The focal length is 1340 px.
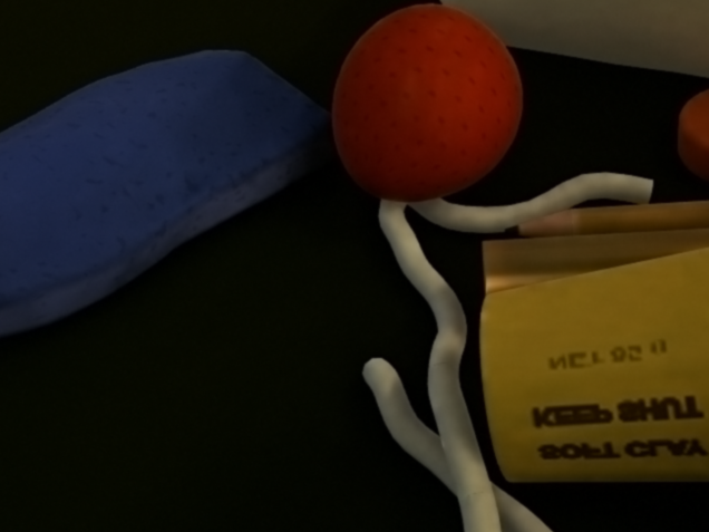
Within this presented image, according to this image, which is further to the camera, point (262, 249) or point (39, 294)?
point (262, 249)

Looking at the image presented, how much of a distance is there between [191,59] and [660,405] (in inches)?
7.79

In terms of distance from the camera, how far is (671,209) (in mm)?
309

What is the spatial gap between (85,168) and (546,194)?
113 mm

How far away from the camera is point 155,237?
319mm

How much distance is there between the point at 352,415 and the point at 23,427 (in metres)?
0.070

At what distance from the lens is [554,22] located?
36.5cm

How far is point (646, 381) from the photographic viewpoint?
225mm

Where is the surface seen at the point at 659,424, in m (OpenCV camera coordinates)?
(0.051, 0.027, 0.226)

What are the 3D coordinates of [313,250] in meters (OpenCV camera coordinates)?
(-0.010, -0.004, 0.325)

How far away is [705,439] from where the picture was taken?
0.225 m

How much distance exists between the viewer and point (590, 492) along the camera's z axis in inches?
9.95

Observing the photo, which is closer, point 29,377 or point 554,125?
point 29,377

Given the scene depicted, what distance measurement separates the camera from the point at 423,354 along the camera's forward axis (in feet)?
0.951

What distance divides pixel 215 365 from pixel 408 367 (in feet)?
0.139

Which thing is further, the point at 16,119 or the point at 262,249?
the point at 16,119

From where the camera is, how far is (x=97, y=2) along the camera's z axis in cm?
45.3
